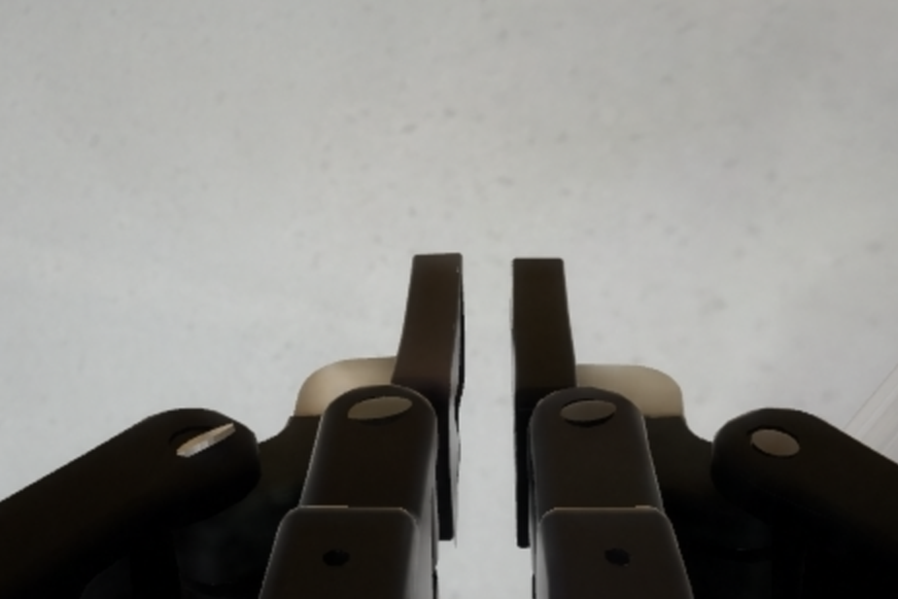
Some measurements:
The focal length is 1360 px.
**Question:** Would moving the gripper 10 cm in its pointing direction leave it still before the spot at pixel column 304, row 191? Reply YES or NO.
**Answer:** YES

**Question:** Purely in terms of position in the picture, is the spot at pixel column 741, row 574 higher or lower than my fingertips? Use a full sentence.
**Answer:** In the picture, the spot at pixel column 741, row 574 appears lower than the fingertips.

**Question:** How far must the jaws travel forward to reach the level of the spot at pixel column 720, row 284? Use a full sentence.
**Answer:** Moving straight along its axis, the tool tip reaches the level of the spot at pixel column 720, row 284 after 23.6 cm.

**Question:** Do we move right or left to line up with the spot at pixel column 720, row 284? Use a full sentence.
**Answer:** Aligning the TCP with the spot at pixel column 720, row 284 requires a shift to the right.

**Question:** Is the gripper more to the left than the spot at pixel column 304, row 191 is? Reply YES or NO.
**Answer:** NO

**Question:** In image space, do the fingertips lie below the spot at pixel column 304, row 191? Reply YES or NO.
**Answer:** YES.

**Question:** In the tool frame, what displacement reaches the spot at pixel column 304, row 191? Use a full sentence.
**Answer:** The fingertips will meet the spot at pixel column 304, row 191 after a gripper-frame move of 7.2 cm to the left, 10.1 cm down and 28.3 cm forward.

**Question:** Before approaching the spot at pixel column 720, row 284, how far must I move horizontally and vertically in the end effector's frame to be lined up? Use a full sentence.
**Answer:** In the gripper's frame, pointing the fingers straight at the spot at pixel column 720, row 284 calls for a shift of 7.1 cm to the right and 11.5 cm down.

